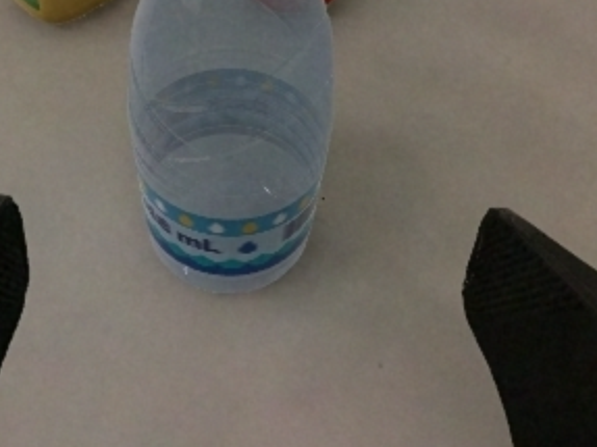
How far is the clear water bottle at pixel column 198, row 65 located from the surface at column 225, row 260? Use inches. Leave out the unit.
3.2
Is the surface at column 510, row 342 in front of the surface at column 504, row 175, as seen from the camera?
yes
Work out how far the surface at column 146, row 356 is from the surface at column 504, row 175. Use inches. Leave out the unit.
7.0
